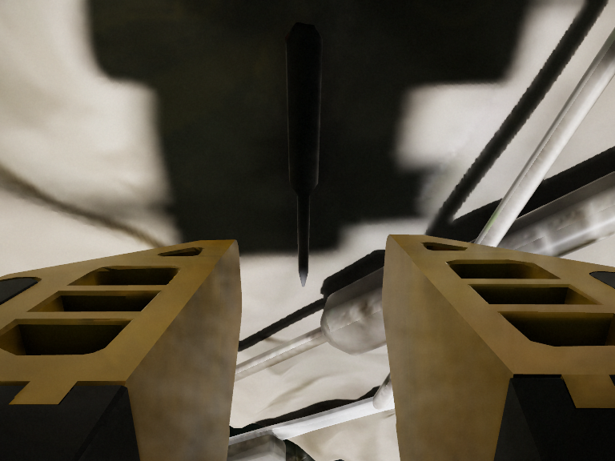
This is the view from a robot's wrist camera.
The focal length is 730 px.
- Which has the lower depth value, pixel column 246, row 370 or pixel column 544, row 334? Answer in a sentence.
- The closer one is pixel column 544, row 334.
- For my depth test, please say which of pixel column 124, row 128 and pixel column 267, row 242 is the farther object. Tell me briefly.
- pixel column 267, row 242
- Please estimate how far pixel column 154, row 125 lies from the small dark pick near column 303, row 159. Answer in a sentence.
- That's roughly 3.2 centimetres.
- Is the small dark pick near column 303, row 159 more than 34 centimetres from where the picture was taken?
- nope
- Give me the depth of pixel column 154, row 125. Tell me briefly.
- Maybe 15.2 centimetres.
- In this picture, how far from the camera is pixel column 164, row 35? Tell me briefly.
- Looks like 13.7 centimetres.
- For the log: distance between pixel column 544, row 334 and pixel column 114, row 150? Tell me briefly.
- About 11.1 centimetres.
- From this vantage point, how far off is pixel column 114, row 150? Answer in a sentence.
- I'd estimate 15.7 centimetres.
